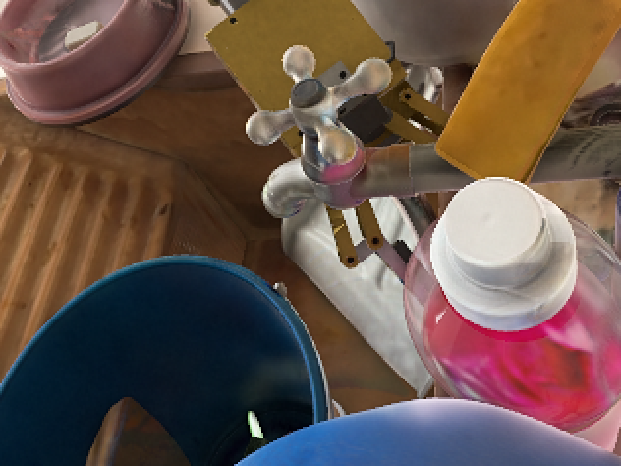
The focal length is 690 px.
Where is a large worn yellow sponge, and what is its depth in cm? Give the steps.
Position in the image: (545, 52)
Opposite edges: (487, 47), (573, 98)
Size in pixels = sqrt((573 - 487)^2 + (98 - 47)^2) = 100 px
True size: about 3.6 cm
Distance = focal length * true size / size in pixels = 690 * 3.6 / 100 = 24.8 cm
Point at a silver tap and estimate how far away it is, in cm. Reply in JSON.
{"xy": [311, 120], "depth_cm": 27.0}
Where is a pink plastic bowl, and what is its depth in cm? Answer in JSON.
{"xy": [130, 50], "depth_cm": 62.8}
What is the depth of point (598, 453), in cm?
15.6
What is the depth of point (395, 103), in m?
0.412
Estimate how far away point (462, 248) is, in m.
0.197
